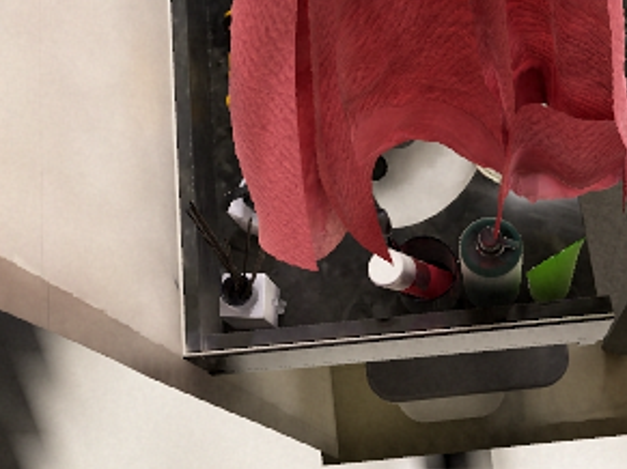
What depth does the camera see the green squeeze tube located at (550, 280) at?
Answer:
About 94.8 centimeters from the camera.
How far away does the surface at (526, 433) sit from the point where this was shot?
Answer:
Somewhere near 187.1 centimeters.
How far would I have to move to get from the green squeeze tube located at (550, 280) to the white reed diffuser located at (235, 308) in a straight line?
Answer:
Roughly 31.0 centimeters in a straight line.
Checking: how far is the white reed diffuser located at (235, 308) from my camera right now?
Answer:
Close to 100.7 centimeters.
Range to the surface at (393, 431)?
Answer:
Roughly 191.6 centimeters.
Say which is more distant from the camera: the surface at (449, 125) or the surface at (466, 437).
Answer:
The surface at (466, 437), I'd say.
